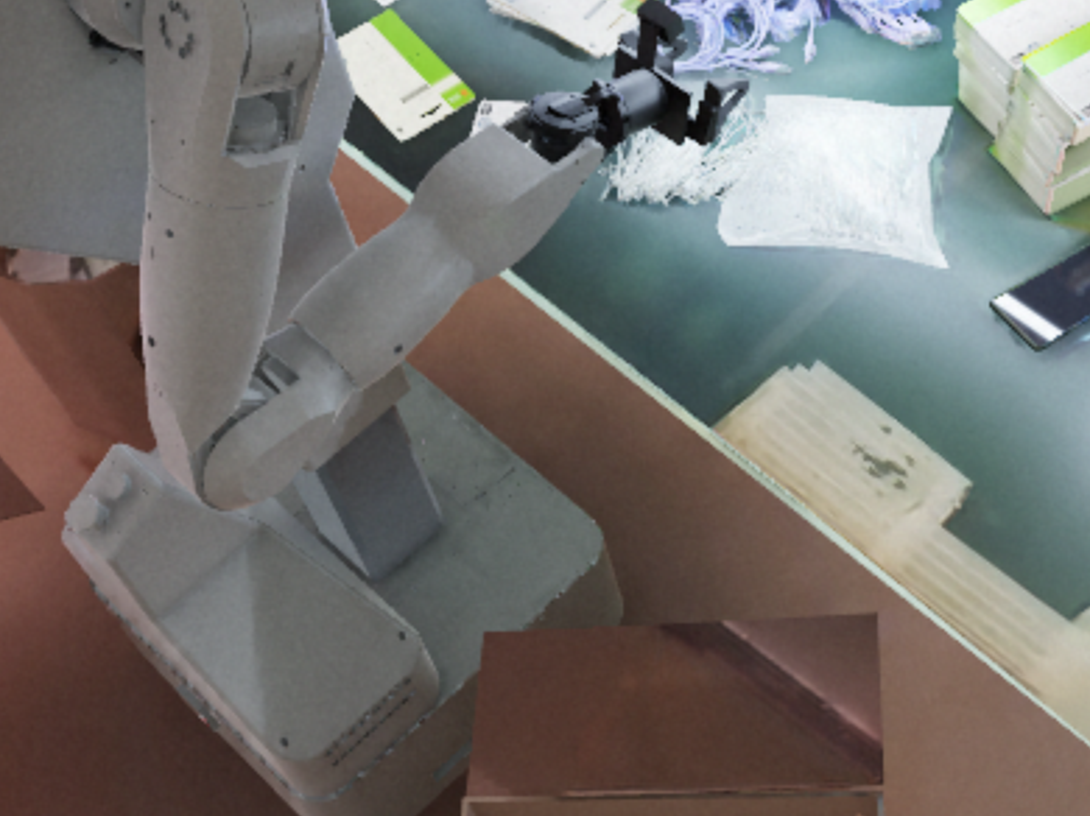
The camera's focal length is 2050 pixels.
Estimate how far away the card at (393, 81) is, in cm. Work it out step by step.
Real size ≈ 10.4 cm
Endpoints: (366, 106), (430, 48)
Size in pixels = sqrt((430 - 366)^2 + (106 - 48)^2) = 86 px
Distance = focal length * real size / size in pixels = 2050 * 10.4 / 86 = 247.9 cm
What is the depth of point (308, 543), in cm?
244.9
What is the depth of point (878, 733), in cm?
217.1
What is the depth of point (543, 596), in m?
2.56
